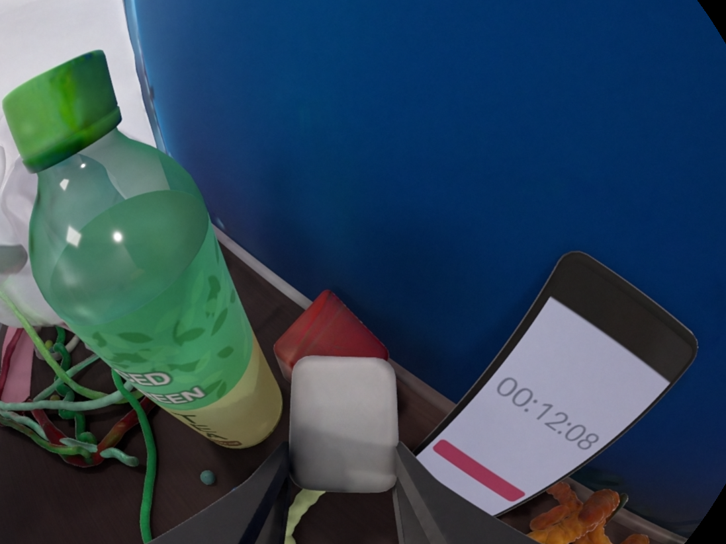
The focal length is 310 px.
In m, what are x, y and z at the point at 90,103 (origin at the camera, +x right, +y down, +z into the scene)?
(-0.058, -0.036, 0.039)

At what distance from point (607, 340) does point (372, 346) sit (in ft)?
0.391

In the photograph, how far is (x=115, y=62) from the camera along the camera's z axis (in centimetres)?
19.5

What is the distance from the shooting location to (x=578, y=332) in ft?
0.303

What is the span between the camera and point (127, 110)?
23.9 centimetres

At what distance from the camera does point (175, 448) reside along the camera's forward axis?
0.156m

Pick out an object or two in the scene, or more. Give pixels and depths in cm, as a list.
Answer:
- black smartphone (513, 420): 11.6 cm
- white rounded block (344, 399): 10.8 cm
- green plastic bottle (149, 236): 5.8 cm

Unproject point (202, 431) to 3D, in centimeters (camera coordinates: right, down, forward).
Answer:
(-8.2, 8.5, 13.0)

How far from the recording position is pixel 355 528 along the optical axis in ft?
0.452

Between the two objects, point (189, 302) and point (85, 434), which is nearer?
point (189, 302)

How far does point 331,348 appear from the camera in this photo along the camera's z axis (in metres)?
0.167

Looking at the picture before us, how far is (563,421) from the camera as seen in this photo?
0.102m

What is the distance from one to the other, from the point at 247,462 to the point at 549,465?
17.4cm

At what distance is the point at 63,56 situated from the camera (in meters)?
0.142

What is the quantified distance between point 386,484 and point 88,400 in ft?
0.792

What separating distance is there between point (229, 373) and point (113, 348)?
0.050 meters

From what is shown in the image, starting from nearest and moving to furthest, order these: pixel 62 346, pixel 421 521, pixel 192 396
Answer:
1. pixel 421 521
2. pixel 192 396
3. pixel 62 346
